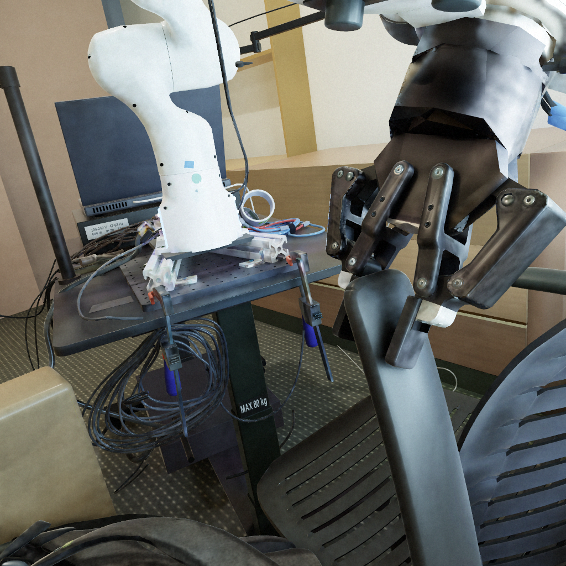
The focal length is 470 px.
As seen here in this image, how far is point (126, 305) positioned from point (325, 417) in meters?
0.984

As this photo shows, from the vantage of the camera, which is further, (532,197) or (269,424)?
(269,424)

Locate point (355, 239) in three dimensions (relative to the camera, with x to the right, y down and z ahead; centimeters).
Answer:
(4.7, -2.9, 30.5)

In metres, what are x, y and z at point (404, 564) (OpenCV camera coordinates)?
(0.265, 0.612, 1.013)

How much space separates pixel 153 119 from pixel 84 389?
154.4 cm

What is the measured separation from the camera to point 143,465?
57.51 inches

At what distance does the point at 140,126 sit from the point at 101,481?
2.703 feet

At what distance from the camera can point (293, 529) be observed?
0.611m

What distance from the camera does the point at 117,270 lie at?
3.462 feet

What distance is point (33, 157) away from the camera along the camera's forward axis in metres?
0.930

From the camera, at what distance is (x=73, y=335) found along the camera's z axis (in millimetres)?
704

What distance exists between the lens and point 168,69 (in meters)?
0.770

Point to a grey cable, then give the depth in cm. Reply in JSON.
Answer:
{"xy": [78, 299], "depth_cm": 76.2}

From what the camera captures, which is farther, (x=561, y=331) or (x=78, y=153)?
(x=78, y=153)

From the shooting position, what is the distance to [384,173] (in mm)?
273

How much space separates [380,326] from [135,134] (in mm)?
1077

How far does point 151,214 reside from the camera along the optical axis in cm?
123.7

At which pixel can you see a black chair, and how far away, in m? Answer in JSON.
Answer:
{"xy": [436, 478], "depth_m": 0.259}

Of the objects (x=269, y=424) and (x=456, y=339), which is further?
(x=456, y=339)
